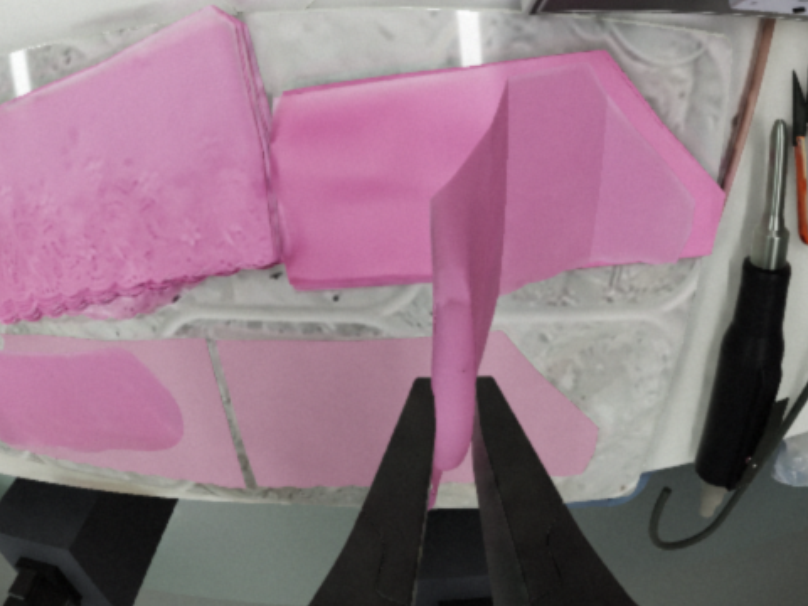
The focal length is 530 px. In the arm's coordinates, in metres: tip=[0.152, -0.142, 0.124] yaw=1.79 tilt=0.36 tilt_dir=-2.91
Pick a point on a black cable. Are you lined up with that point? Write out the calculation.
Black cable: at (653, 526)
Where the gripper would land: (431, 206)
Gap right in the picture ≈ 0.177 m
Gap up in the picture ≈ -0.256 m
Picture right, in the arm's axes = (cos(yaw), sin(yaw)) = (cos(1.79), sin(1.79)) = (-0.217, 0.976)
Picture up, in the arm's axes = (-sin(yaw), cos(yaw)) = (-0.976, -0.217)
Move = gap right · picture right + gap up · picture up = 0.177 · (-0.217, 0.976) + (-0.256) · (-0.976, -0.217) = (0.211, 0.228) m
Target = tip + move = (0.152, -0.142) + (0.211, 0.228) = (0.363, 0.086) m
Distance to move = √(0.211² + 0.228²) = 0.311 m
Lined up (within 0.02 m)? 0.311 ≥ 0.02, so no
